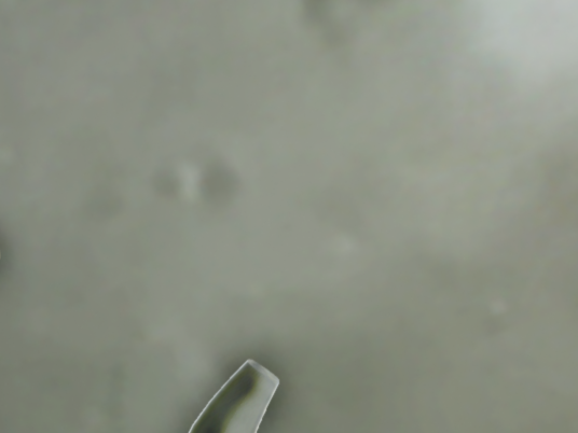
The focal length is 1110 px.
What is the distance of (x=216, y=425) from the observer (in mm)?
258

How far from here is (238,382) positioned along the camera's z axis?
25.7 centimetres

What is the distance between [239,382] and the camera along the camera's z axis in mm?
257

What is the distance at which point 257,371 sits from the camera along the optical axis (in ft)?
0.840

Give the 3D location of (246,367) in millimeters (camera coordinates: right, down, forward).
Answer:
(-10, 35, 257)

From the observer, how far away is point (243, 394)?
0.257 meters

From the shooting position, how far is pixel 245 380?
0.842ft

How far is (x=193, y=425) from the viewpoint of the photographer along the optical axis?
0.854 ft

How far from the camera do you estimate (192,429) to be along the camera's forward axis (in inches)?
10.23

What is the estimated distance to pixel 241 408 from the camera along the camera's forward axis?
0.843 ft

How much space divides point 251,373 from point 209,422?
1.5 centimetres

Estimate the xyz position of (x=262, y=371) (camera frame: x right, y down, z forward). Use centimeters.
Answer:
(-0.6, 3.6, 25.8)

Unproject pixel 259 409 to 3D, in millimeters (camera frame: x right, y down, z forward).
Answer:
(-7, 45, 257)
